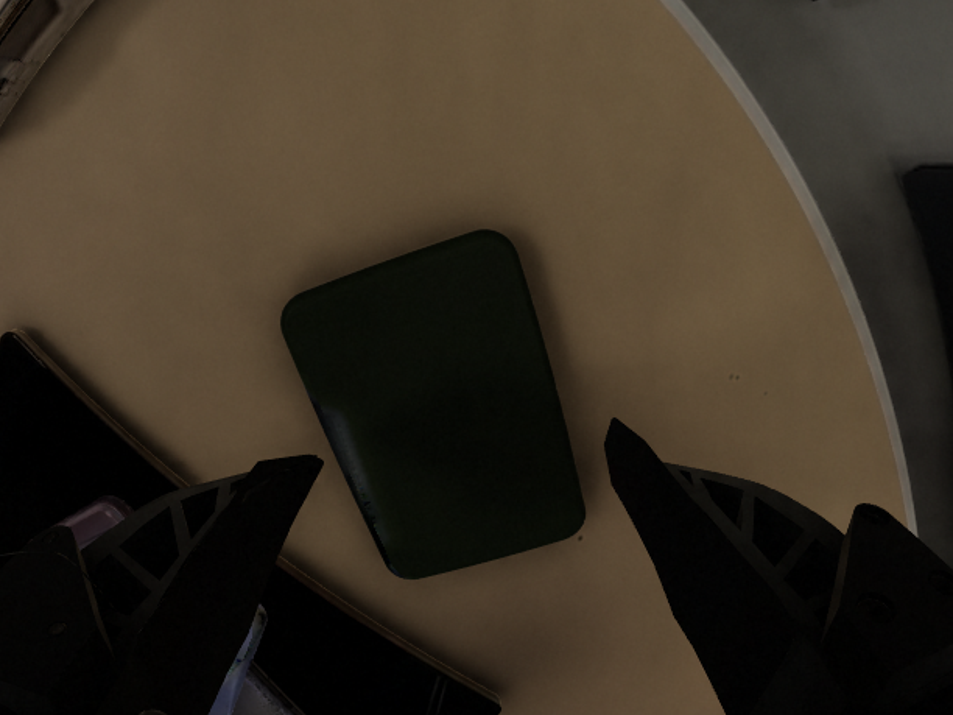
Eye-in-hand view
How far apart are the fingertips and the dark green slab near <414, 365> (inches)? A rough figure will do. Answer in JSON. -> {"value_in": 1}
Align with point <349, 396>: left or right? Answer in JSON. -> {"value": "left"}
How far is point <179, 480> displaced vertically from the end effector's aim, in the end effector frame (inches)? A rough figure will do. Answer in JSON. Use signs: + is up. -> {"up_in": -1}
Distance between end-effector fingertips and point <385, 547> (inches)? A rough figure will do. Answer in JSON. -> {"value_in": 2}
